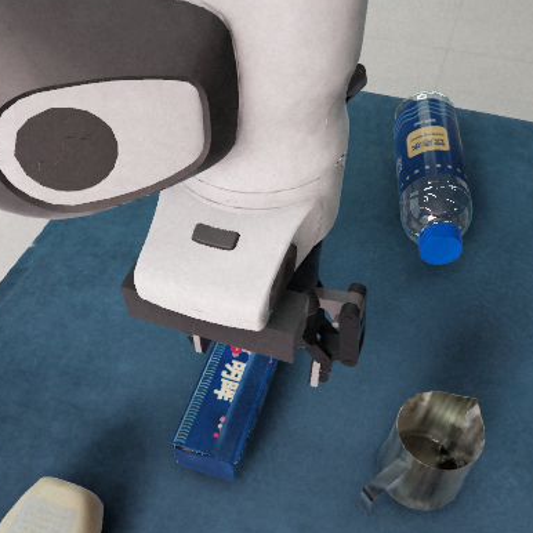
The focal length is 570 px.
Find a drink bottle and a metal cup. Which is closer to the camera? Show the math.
Drink bottle: pixel (445, 198), depth ~ 53.8 cm
Metal cup: pixel (437, 425), depth ~ 45.4 cm
Depths: 45.4 < 53.8
Closer: metal cup
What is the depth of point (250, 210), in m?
0.26
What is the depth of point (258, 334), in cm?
27.7
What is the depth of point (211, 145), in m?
0.21
